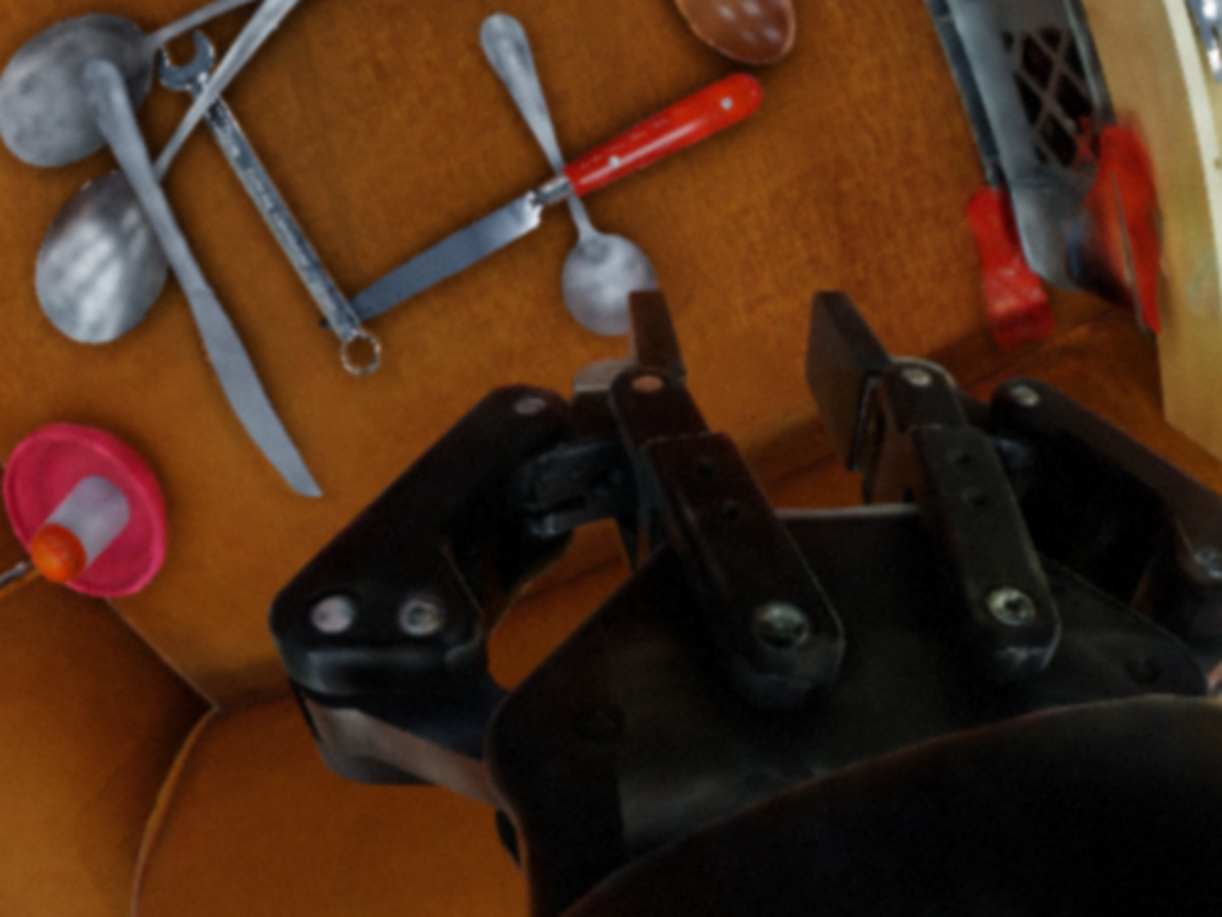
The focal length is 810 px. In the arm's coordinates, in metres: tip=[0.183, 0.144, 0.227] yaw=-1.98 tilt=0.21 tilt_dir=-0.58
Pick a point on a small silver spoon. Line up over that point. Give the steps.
Small silver spoon: pixel (604, 262)
Spot straight below the gripper: (645, 235)
Error right in the image ≈ -0.019 m
Error up in the image ≈ -0.009 m
Image right, in the arm's axes = (cos(yaw), sin(yaw)) = (cos(-1.98), sin(-1.98)) = (-0.398, -0.917)
Image up, in the arm's axes = (-sin(yaw), cos(yaw)) = (0.917, -0.398)
Move = error right × image right + error up × image up = -0.019 × (-0.398, -0.917) + (-0.009) × (0.917, -0.398) = (-0.001, 0.021) m
New position = tip + move = (0.183, 0.144) + (-0.001, 0.021) = (0.182, 0.165) m
Length of the move = √((-0.001)² + 0.021²) = 0.021 m
Lined up before the move (within 0.02 m)? 0.021 ≥ 0.02, so no
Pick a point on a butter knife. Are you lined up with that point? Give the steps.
Butter knife: pixel (116, 123)
Spot straight below the gripper: (645, 235)
Error right in the image ≈ -0.218 m
Error up in the image ≈ 0.066 m
Image right, in the arm's axes = (cos(yaw), sin(yaw)) = (cos(-1.98), sin(-1.98)) = (-0.398, -0.917)
Image up, in the arm's axes = (-sin(yaw), cos(yaw)) = (0.917, -0.398)
Move = error right × image right + error up × image up = -0.218 × (-0.398, -0.917) + 0.066 × (0.917, -0.398) = (0.147, 0.174) m
New position = tip + move = (0.183, 0.144) + (0.147, 0.174) = (0.330, 0.318) m
Length of the move = √(0.147² + 0.174²) = 0.228 m
Lined up (within 0.02 m)? 0.228 ≥ 0.02, so no
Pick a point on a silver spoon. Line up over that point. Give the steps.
Silver spoon: pixel (81, 257)
Spot straight below the gripper: (645, 235)
Error right in the image ≈ -0.254 m
Error up in the image ≈ 0.008 m (measured parallel to the ground, though from here the point appears below the landing spot)
Image right, in the arm's axes = (cos(yaw), sin(yaw)) = (cos(-1.98), sin(-1.98)) = (-0.398, -0.917)
Image up, in the arm's axes = (-sin(yaw), cos(yaw)) = (0.917, -0.398)
Move = error right × image right + error up × image up = -0.254 × (-0.398, -0.917) + 0.008 × (0.917, -0.398) = (0.108, 0.230) m
New position = tip + move = (0.183, 0.144) + (0.108, 0.230) = (0.291, 0.374) m
Length of the move = √(0.108² + 0.230²) = 0.254 m
Lined up before the move (within 0.02 m)? 0.254 ≥ 0.02, so no
